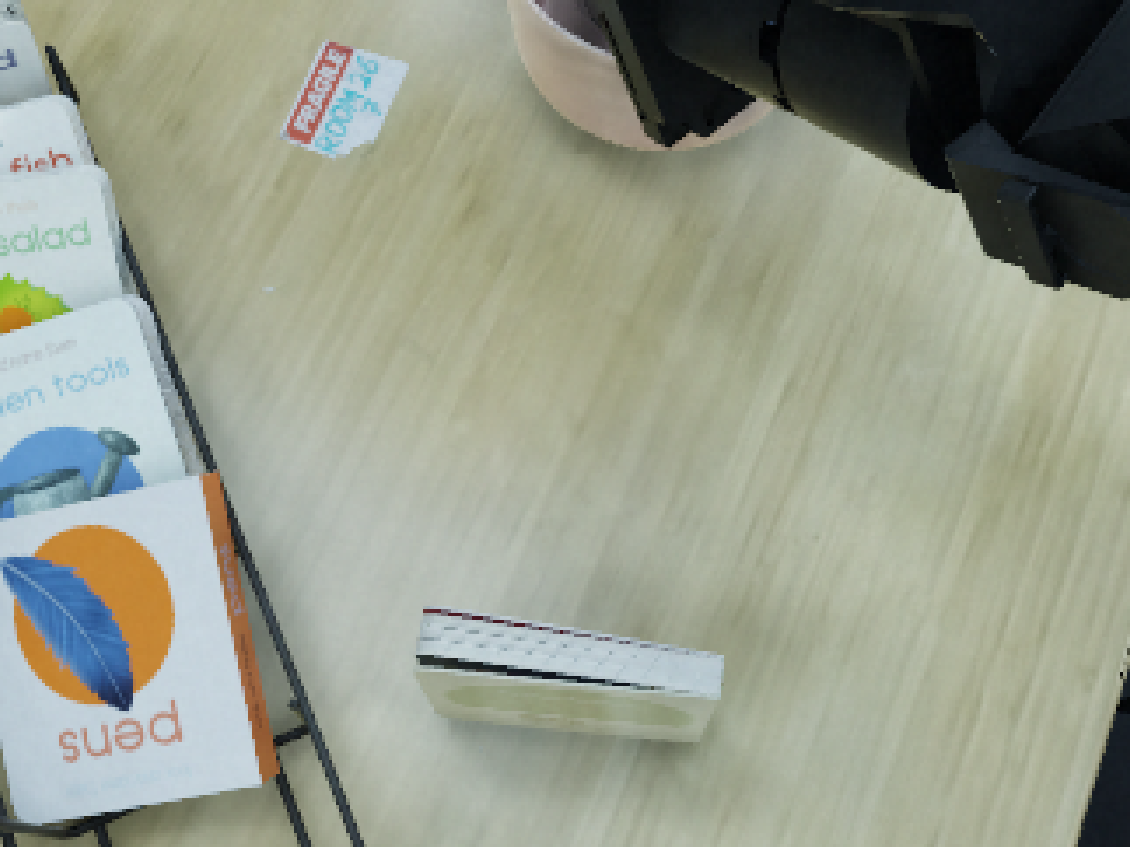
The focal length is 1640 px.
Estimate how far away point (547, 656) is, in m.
0.470
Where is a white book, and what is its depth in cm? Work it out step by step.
Pixel: (596, 666)
Edge pixels: (416, 656), (716, 706)
Size in pixels = √((716 - 416)² + (706 - 656)²) = 304 px
Real size ≈ 8.9 cm
Distance from the camera = focal length · real size / size in pixels = 1640 · 8.9 / 304 = 48.0 cm
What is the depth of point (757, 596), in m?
0.575
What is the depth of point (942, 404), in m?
0.603
